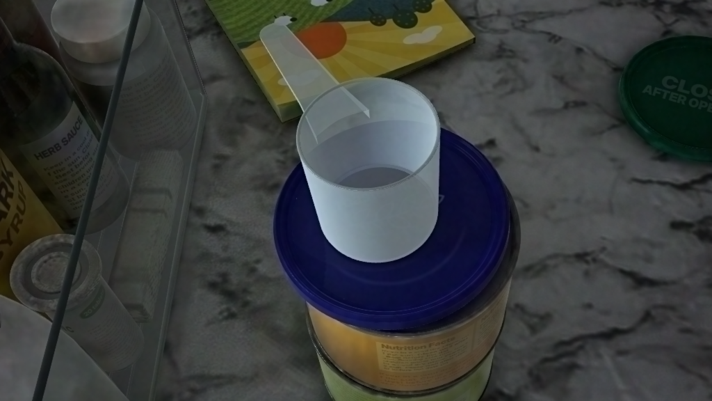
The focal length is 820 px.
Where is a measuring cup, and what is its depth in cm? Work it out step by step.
Pixel: (384, 136)
Opposite edges: (298, 153), (434, 109)
Size in the image = sqrt((434 - 298)^2 + (153 - 109)^2) = 143 px
Physical size ≈ 4.7 cm
Depth = focal length * physical size / size in the image = 820 * 4.7 / 143 = 27.0 cm
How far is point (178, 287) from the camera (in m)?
0.433
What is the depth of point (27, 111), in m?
0.362
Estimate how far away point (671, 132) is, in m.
0.457
